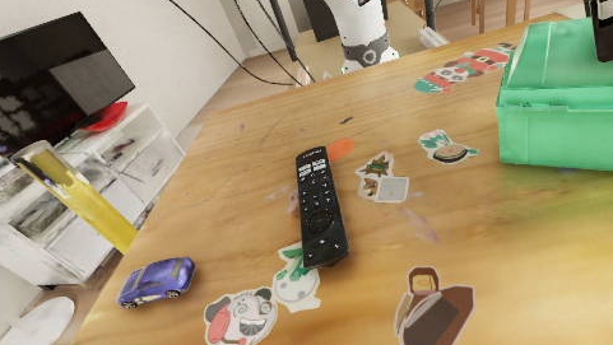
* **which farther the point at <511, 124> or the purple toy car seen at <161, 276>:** purple toy car seen at <161, 276>
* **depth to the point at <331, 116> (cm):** 43.1
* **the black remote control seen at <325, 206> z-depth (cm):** 27.3
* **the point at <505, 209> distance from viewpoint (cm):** 22.5
